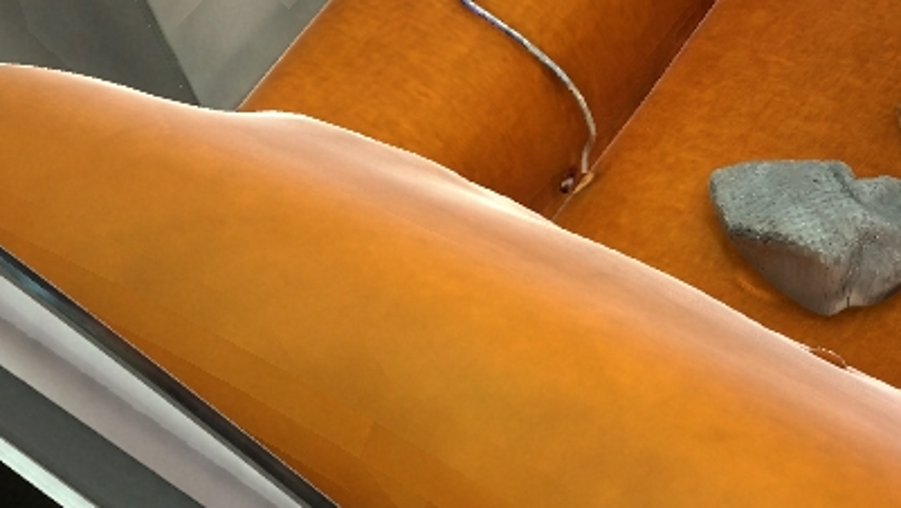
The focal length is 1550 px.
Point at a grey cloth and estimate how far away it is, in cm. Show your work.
Position in the image: (836, 219)
Edges: (830, 161), (830, 314)
Apparent span = 314 - 161 = 153 px
True span ~ 10.8 cm
Depth = focal length * true span / apparent span = 1550 * 10.8 / 153 = 109.4 cm
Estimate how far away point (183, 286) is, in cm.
67.3
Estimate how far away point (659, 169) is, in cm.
122.4
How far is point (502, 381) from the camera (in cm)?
61.4
